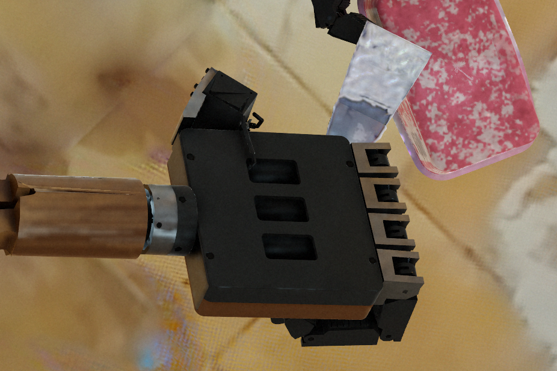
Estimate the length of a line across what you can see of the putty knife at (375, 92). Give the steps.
Physical span ≈ 4.3 cm
Edges: (345, 77), (399, 104)
Apparent span = sqrt((399 - 345)^2 + (104 - 77)^2) = 60 px
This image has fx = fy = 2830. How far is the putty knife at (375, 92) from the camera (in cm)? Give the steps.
Distance = focal length * physical span / apparent span = 2830 * 4.3 / 60 = 202.8 cm
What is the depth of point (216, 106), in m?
1.850
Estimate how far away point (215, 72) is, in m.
1.861
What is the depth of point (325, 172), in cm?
185.2
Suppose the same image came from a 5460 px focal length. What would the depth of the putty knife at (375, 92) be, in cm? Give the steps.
Distance = focal length * physical span / apparent span = 5460 * 4.3 / 60 = 391.3 cm
